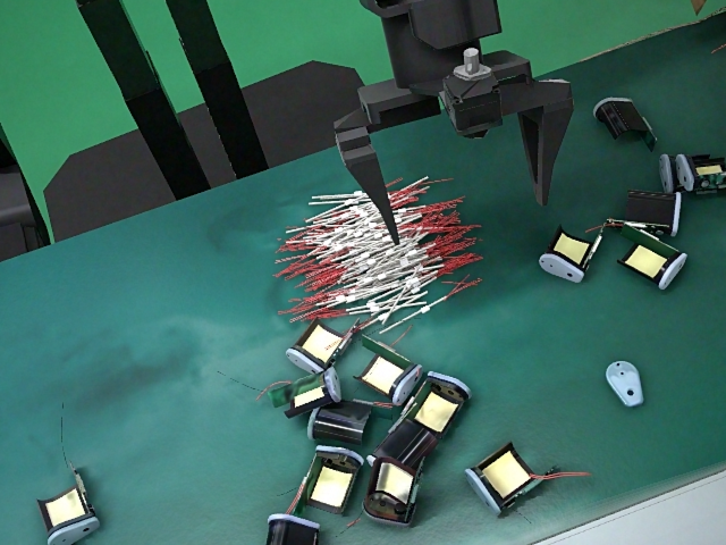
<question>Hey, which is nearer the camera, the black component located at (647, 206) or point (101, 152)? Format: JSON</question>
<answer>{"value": "black component located at (647, 206)"}</answer>
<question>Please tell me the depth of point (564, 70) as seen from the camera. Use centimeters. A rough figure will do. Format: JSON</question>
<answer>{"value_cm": 78}</answer>
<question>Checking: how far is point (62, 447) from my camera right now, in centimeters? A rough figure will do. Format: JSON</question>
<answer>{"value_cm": 63}</answer>
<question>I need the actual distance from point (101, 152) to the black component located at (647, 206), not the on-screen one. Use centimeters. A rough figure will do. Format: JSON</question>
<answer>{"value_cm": 111}</answer>
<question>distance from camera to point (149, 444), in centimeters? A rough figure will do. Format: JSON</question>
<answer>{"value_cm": 63}</answer>
